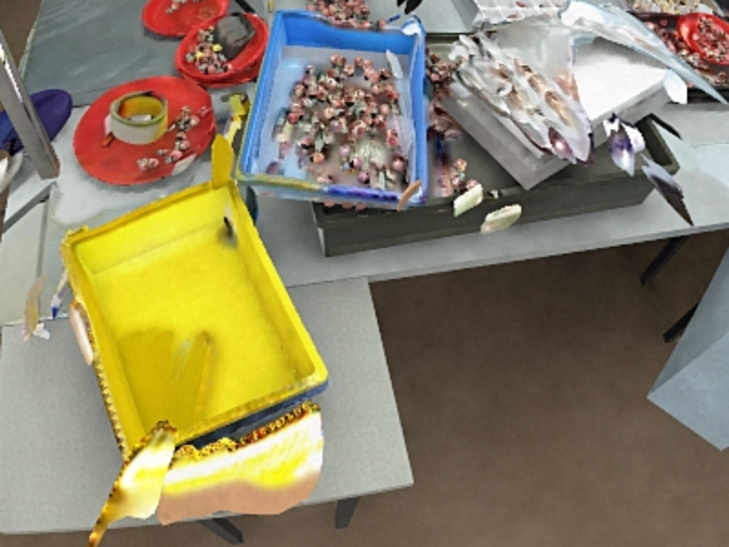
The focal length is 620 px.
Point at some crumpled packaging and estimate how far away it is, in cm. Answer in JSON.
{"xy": [544, 86], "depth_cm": 87.5}
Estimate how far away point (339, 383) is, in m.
0.840
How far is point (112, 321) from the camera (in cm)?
81.6
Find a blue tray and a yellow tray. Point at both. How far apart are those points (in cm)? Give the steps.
Blue tray: at (310, 104), depth ≈ 90.6 cm
Yellow tray: at (159, 343), depth ≈ 80.2 cm
Gap in the image plane ≈ 39.6 cm
Depth gap = 90.6 - 80.2 = 10.4 cm
Total distance = √(gap in the image plane² + depth gap²) = √(39.6² + 10.4²) = 40.9 cm
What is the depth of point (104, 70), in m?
1.137
